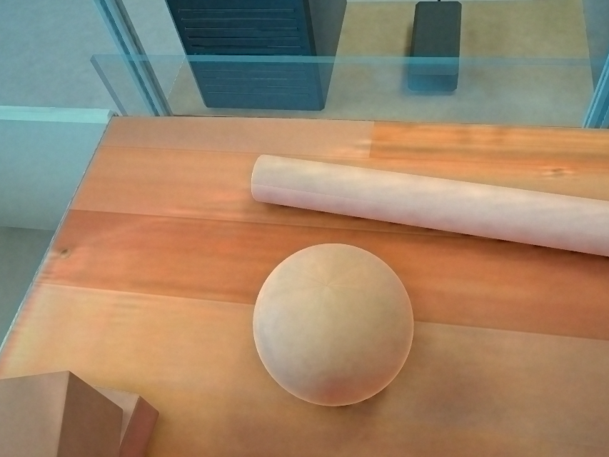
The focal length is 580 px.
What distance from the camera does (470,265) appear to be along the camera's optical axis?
0.178m

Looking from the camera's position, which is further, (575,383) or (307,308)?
(575,383)

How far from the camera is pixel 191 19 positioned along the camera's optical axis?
2.101 feet

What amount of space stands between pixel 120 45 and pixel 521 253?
1.929 feet

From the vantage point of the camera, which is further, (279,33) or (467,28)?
(467,28)

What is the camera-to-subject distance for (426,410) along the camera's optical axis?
15.5 centimetres

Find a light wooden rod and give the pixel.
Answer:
(425,204)

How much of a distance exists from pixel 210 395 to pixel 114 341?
3.7cm

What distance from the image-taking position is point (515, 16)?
78.4cm

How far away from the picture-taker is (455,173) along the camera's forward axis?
197 millimetres

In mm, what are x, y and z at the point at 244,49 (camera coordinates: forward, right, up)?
(666, -69, 204)

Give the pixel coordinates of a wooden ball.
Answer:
(333, 306)

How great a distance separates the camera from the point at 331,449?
0.153 m

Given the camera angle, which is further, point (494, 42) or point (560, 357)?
point (494, 42)

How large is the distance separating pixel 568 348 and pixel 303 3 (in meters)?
0.520

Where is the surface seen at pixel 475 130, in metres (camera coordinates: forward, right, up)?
(0.207, 0.061, 0.035)

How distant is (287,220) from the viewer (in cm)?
19.6

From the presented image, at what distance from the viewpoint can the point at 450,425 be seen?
0.152 m

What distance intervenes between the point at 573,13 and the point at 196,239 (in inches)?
29.73
